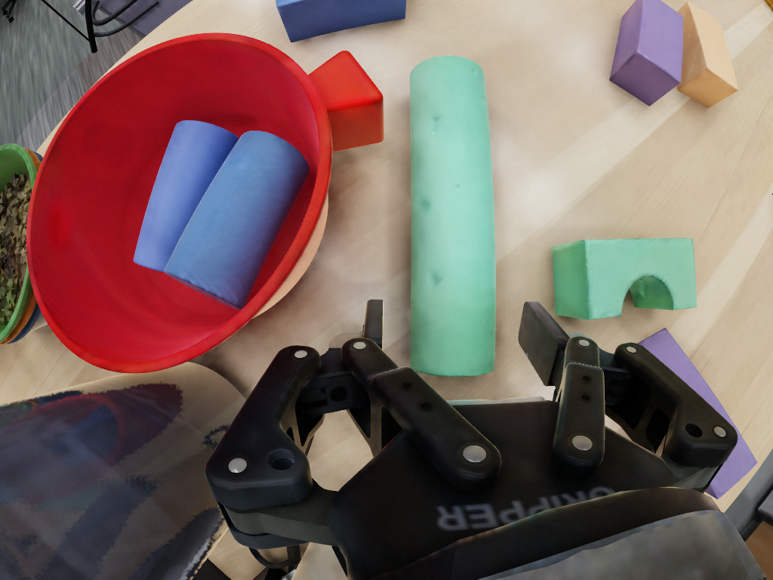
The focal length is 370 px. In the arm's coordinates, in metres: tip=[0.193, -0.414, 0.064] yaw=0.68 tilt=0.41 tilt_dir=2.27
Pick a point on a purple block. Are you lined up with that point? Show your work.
Purple block: at (645, 78)
Spot straight below the gripper: (445, 312)
Gap right in the image ~ 0.132 m
Gap up in the image ~ 0.148 m
Image right, in the arm's axes = (cos(yaw), sin(yaw)) = (cos(0.68), sin(0.68)) = (0.778, 0.629)
Image up, in the arm's axes = (-sin(yaw), cos(yaw)) = (-0.629, 0.778)
Move = gap right * image right + gap up * image up = 0.132 * (0.778, 0.629) + 0.148 * (-0.629, 0.778) = (0.010, 0.198) m
Goal = tip + move = (0.193, -0.414) + (0.010, 0.198) = (0.203, -0.216) m
Length of the move = sqrt(0.010**2 + 0.198**2) = 0.198 m
Lined up (within 0.02 m)? 0.198 >= 0.02, so no
